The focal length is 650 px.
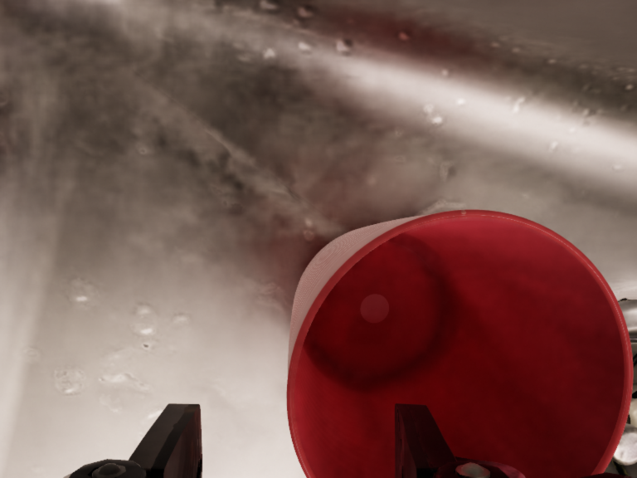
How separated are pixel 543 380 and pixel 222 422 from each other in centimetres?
10.5

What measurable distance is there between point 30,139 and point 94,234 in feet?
0.11

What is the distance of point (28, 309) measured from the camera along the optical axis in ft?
0.67

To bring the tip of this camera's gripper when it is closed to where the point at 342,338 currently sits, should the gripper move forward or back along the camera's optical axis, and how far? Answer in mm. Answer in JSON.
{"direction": "forward", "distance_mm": 73}

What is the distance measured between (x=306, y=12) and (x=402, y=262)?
87mm

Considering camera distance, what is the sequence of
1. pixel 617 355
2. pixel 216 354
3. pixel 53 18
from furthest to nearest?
1. pixel 216 354
2. pixel 53 18
3. pixel 617 355

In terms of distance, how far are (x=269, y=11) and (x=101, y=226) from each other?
85 mm

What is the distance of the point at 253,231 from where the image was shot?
0.697 feet

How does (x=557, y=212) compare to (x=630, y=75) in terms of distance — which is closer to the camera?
(x=630, y=75)

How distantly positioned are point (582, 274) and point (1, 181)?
0.539 ft

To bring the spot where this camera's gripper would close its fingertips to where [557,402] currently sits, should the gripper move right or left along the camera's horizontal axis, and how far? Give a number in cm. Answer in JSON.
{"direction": "right", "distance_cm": 6.5}

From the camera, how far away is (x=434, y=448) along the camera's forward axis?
117 mm

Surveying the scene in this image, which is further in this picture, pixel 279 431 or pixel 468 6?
pixel 279 431

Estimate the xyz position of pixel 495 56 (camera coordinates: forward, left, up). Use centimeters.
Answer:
(20.3, -5.6, 5.7)

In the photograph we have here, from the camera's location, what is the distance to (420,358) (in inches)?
8.80

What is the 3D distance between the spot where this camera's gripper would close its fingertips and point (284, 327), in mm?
73

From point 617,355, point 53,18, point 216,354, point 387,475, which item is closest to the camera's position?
point 617,355

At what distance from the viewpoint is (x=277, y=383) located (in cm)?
21.9

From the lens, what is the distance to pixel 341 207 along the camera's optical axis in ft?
0.71

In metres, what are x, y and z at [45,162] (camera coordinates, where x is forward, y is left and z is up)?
(0.199, 0.084, 0.024)

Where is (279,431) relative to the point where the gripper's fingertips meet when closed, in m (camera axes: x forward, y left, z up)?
(0.074, 0.009, -0.018)

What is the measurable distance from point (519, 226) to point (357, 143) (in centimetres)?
8.6

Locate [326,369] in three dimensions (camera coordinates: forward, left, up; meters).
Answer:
(0.217, -0.003, -0.044)

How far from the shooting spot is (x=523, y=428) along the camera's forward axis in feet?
0.56

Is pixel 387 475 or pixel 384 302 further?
pixel 384 302

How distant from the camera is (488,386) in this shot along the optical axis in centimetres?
19.2

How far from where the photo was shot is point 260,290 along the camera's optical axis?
0.704 ft
